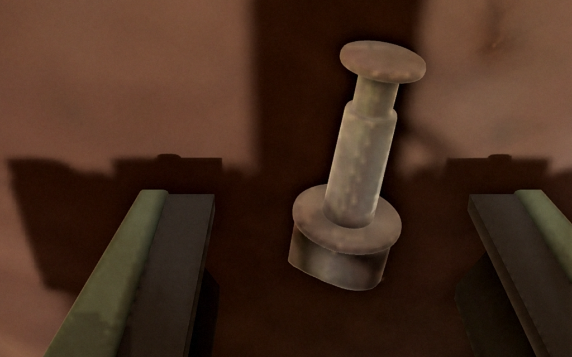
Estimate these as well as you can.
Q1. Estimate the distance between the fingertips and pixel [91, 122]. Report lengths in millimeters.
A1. 49

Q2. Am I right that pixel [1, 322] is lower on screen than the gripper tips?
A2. Yes

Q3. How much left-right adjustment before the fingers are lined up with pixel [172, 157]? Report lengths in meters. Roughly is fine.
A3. left by 0.03

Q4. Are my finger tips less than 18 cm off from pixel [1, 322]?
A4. Yes

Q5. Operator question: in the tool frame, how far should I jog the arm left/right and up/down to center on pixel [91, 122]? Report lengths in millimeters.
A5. left by 44, up by 17

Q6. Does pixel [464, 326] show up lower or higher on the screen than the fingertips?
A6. Lower

